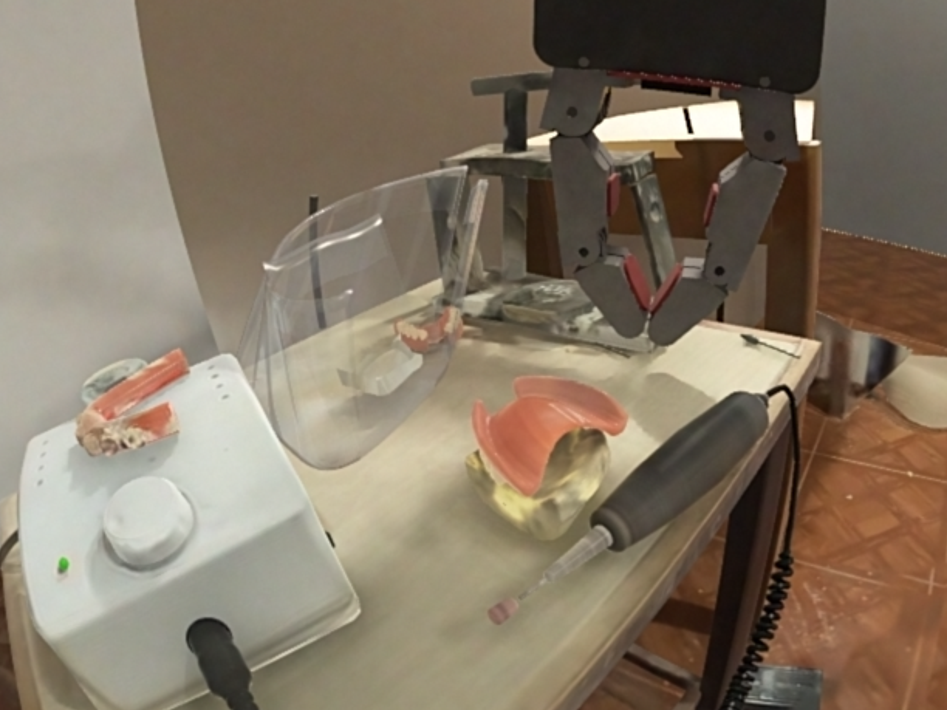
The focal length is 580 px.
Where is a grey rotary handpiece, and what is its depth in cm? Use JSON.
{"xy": [692, 478], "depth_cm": 22.2}
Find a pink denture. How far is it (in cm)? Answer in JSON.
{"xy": [105, 415], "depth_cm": 19.2}
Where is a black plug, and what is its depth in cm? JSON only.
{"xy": [222, 676], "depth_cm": 14.7}
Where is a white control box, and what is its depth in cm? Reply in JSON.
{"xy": [279, 580], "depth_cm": 18.0}
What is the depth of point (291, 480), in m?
0.185
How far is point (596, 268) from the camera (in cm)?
31.5
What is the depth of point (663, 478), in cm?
21.8
